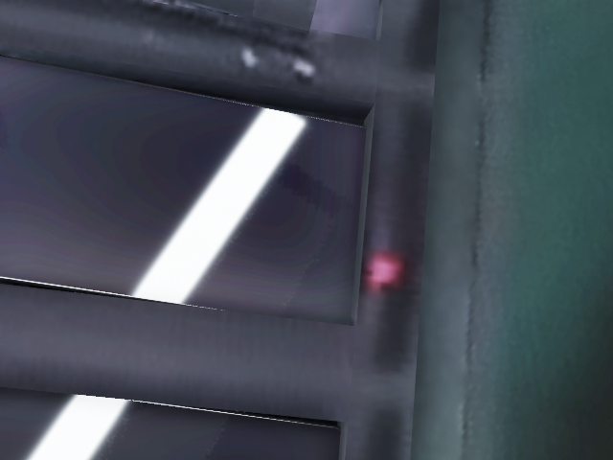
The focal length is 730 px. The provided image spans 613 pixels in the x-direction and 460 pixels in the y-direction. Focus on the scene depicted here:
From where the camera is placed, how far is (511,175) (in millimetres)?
303

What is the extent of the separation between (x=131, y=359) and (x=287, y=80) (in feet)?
0.367

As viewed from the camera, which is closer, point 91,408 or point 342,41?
point 91,408

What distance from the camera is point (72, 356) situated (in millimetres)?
231

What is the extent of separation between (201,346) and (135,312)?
0.079 ft

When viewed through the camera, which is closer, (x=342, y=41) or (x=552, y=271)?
(x=342, y=41)

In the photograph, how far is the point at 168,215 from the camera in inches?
10.02

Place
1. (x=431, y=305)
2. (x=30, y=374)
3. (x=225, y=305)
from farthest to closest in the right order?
(x=431, y=305)
(x=225, y=305)
(x=30, y=374)

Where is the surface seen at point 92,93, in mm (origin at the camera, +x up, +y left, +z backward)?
(49, 76, -260)

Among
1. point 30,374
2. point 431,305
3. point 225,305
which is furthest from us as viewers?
point 431,305

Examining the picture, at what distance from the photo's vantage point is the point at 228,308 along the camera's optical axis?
25.1 cm

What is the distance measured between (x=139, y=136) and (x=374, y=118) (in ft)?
0.277

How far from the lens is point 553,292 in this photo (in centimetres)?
29.4

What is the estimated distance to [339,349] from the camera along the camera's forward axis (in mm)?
245

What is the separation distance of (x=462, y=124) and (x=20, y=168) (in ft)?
0.569

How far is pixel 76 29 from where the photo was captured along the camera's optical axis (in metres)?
0.255

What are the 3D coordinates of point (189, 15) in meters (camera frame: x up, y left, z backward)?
(0.077, 0.042, -0.263)

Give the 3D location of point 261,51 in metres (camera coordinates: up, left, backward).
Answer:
(0.065, 0.016, -0.264)

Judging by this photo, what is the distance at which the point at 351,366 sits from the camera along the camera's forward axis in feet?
0.802

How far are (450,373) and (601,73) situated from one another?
151 mm

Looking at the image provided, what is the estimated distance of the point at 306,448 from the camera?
24.6cm

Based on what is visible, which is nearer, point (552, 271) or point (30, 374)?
point (30, 374)

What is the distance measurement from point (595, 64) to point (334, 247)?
0.154 m
